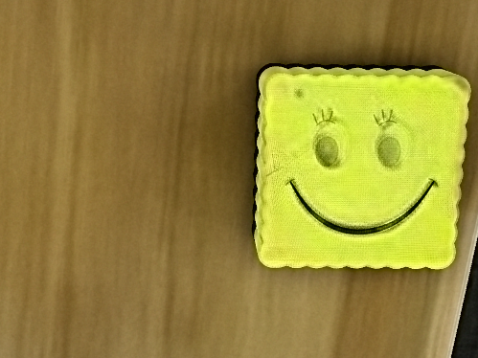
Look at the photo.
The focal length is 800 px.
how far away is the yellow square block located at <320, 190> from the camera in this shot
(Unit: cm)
19.9 cm
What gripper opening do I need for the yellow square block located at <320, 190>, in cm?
5.1 cm
